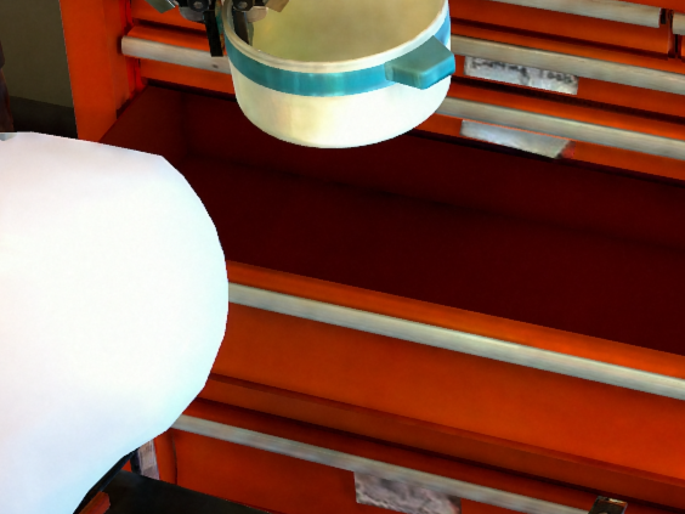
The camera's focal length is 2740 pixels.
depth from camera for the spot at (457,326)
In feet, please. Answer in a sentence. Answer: The depth is 5.0 ft.
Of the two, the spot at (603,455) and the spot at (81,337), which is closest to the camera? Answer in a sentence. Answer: It looks like the spot at (81,337) is nearer.
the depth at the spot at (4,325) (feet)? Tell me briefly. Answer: Close to 2.8 ft.
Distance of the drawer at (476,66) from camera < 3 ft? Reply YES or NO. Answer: NO.
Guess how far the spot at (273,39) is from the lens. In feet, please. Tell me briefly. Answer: 5.1 ft from the camera.
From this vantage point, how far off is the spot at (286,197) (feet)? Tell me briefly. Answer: Estimated at 5.8 ft.
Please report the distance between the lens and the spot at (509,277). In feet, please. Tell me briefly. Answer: Somewhere near 5.5 ft.
